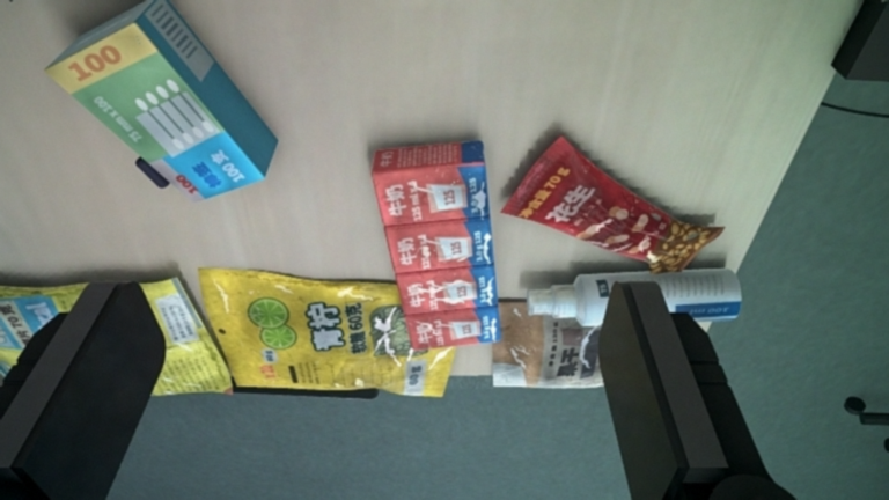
**Question:** What's the along-axis gap between the gripper tips and the yellow bag near (x=327, y=321)? Answer in a sentence.
**Answer:** Along the gripper's pointing direction, the yellow bag near (x=327, y=321) lies ahead of the fingertips by 11.3 in.

**Question:** Left/right offset of pixel (x=445, y=54) with respect to the end effector? Tell me briefly.
**Answer:** Measured left/right from the fingertips, pixel (x=445, y=54) sits 0.5 in right.

**Question:** Tell me whether the jaws would still fall short of the red snack bag near (x=612, y=227) once pushed 20 in along their axis.
**Answer:** No.

